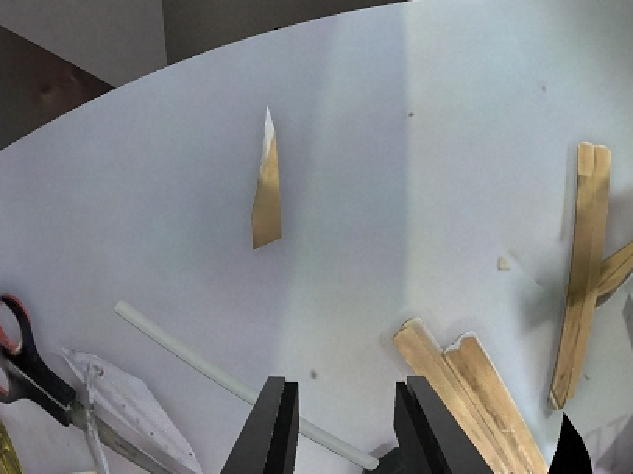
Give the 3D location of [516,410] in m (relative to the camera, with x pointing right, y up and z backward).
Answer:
(0.106, -0.090, -0.185)

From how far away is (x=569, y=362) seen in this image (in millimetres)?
178

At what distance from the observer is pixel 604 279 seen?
0.180 m

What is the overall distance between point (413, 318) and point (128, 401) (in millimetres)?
154

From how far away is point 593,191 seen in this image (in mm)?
176

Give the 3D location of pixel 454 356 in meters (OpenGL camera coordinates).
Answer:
(0.066, -0.056, -0.182)

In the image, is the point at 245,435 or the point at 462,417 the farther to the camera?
the point at 462,417

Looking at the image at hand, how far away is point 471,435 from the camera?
0.606 feet

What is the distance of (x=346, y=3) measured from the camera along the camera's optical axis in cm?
49.9

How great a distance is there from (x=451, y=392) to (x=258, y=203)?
0.129 meters

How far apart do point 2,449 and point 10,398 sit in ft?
0.106

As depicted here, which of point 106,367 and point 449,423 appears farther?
point 106,367

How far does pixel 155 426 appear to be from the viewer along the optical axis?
19.1 cm

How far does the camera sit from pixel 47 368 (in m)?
0.189

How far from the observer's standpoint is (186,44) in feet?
1.667

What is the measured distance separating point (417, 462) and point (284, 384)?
0.036m

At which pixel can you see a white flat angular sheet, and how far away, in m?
(114, 381), 0.190 m
